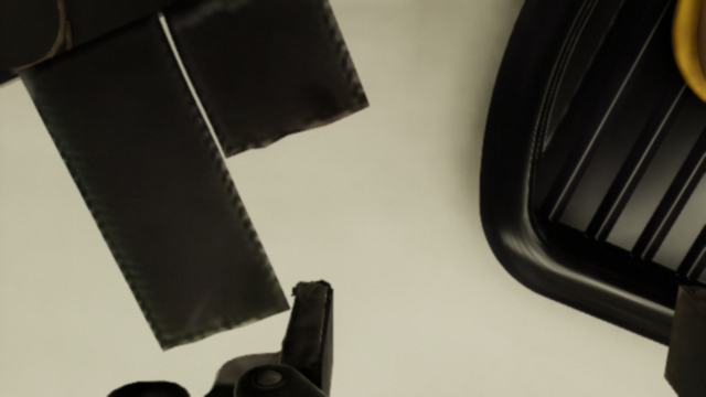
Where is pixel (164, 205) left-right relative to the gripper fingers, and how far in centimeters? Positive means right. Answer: -10.0
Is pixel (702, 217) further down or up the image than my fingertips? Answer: up
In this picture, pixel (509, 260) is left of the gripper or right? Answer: right
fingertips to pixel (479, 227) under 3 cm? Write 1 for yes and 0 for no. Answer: 0
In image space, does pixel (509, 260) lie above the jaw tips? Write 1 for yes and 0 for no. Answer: 1
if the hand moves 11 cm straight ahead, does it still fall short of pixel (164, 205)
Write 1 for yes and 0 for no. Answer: 0
